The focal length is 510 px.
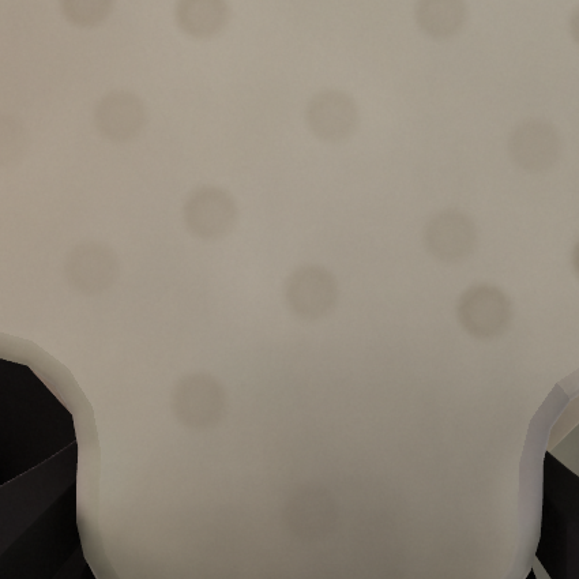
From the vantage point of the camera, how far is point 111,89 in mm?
64

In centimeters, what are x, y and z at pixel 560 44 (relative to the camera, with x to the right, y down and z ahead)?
(3.4, -3.1, 6.0)

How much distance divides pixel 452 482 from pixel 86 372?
47mm

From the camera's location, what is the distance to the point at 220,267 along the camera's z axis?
64mm

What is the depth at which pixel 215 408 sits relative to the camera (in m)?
0.065

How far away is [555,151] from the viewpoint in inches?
2.37

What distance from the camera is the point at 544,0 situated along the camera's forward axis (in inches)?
2.35

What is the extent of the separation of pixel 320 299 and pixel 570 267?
31 millimetres

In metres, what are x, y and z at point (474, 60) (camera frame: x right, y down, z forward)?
(0.023, -0.029, 0.061)

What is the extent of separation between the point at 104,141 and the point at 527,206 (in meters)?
0.053

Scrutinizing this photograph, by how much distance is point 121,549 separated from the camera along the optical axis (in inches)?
2.61

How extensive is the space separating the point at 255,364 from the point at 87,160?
0.033 m

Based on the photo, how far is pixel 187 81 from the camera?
6.3 centimetres

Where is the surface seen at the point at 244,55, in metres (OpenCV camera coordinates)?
(-0.006, -0.030, 0.063)

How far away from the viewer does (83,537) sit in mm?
68

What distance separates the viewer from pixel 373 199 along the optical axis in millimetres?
62

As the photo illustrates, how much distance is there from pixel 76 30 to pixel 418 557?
7.8 cm

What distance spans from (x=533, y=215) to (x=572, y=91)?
0.054ft
